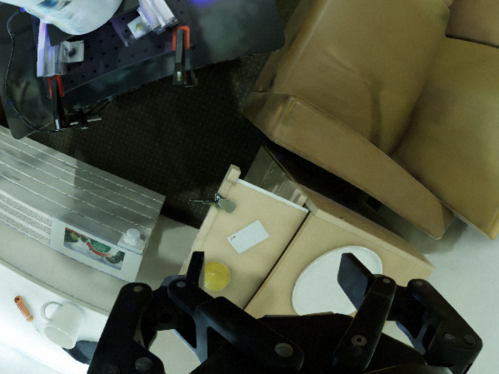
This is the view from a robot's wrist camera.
Estimate the sideways and vertical offset of the spot at (182, 29) from the gripper's line of sight. Tell me briefly. -> The move is 10.8 cm to the left and 26.3 cm up.
how far to strafe and how far to raise or lower to aim at the spot at (243, 12)
Tell me briefly. -> Move the gripper 0.5 cm to the left and 30.8 cm up.
Sideways adjustment for the spot at (219, 207)? Tell me briefly. -> Roughly 5.3 cm to the left for the spot at (219, 207).
How far forward until the jaws are level with the white card at (244, 237)? Tell me briefly. -> Looks like 41.2 cm.
